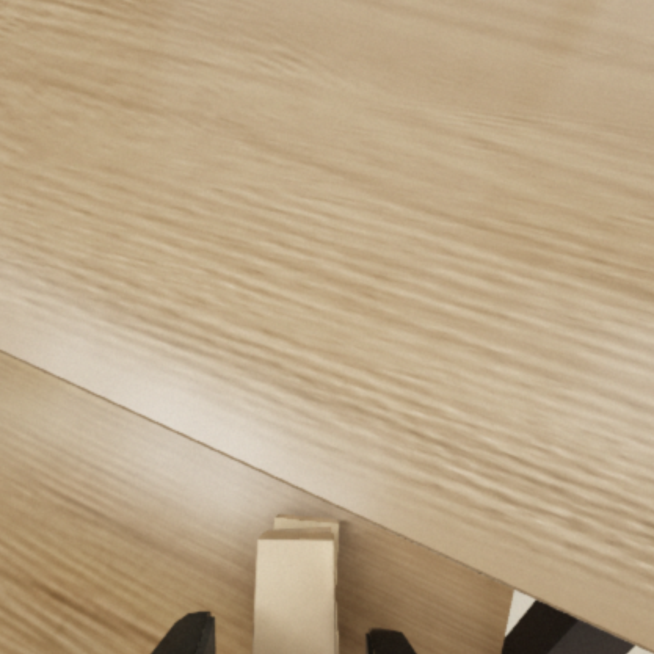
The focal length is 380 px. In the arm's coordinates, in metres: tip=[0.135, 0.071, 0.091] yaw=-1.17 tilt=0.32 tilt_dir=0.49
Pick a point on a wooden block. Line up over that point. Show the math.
Wooden block: pixel (301, 521)
Spot straight below the gripper: (293, 623)
Error right in the picture ≈ 0.001 m
Error up in the picture ≈ 0.028 m
Picture right, in the arm's axes = (cos(yaw), sin(yaw)) = (cos(-1.17), sin(-1.17)) = (0.390, -0.921)
Picture up, in the arm's axes = (-sin(yaw), cos(yaw)) = (0.921, 0.390)
Move = error right × picture right + error up × picture up = 0.001 × (0.390, -0.921) + 0.028 × (0.921, 0.390) = (0.026, 0.010) m
New position = tip + move = (0.135, 0.071) + (0.026, 0.010) = (0.161, 0.081) m
Length of the move = √(0.026² + 0.010²) = 0.028 m
Lined up before moving (within 0.02 m)? 0.028 ≥ 0.02, so no
